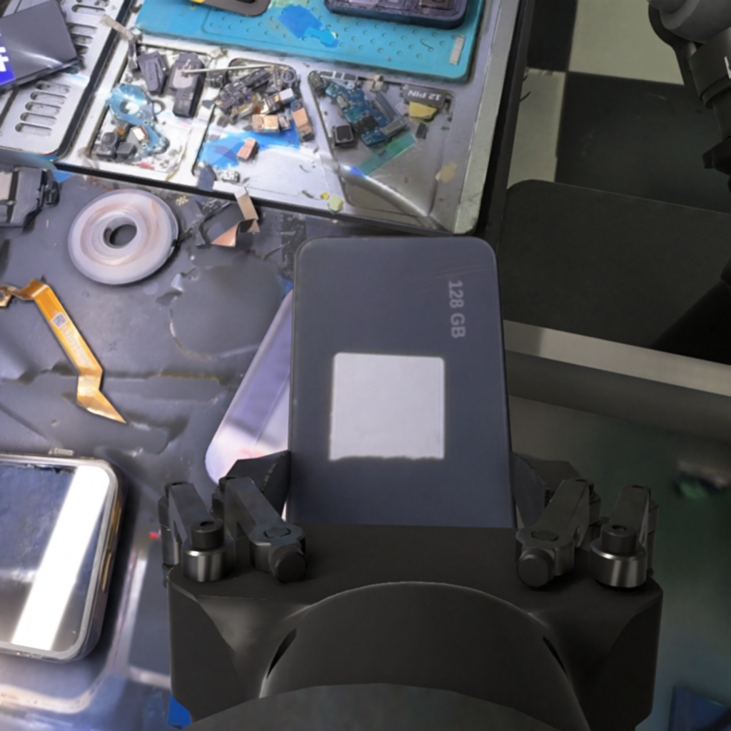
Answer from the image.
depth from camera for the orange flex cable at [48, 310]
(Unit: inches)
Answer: 12.5
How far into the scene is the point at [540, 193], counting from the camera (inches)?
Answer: 40.1
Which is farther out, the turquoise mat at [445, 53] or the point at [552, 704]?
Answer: turquoise mat at [445, 53]
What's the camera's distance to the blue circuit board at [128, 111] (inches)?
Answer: 13.5
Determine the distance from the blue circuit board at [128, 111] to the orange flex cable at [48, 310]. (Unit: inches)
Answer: 4.4
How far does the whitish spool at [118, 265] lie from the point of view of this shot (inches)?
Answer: 12.5
